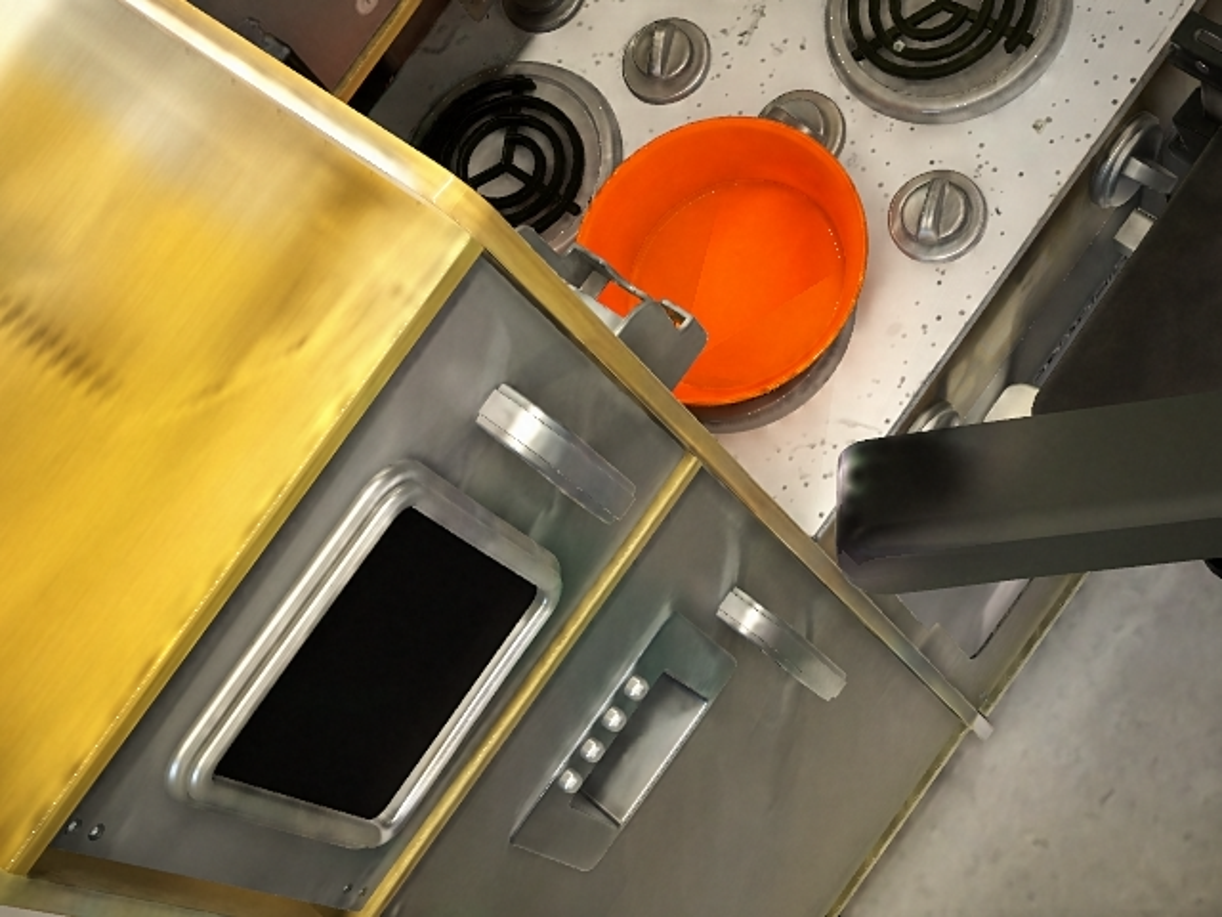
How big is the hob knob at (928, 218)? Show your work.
Real size ≈ 3.5 cm
Edge pixels: (911, 236), (958, 189)
Size in the image = √((958 − 911)² + (236 − 189)²) = 66 px
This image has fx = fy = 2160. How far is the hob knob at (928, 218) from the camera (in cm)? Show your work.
Distance from the camera = focal length × real size ÷ size in the image = 2160 × 3.5 ÷ 66 = 114.5 cm
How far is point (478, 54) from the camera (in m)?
1.27
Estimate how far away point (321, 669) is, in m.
0.80
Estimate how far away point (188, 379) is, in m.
0.74
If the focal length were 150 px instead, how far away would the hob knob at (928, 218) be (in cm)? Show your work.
Distance from the camera = focal length × real size ÷ size in the image = 150 × 3.5 ÷ 66 = 8.0 cm
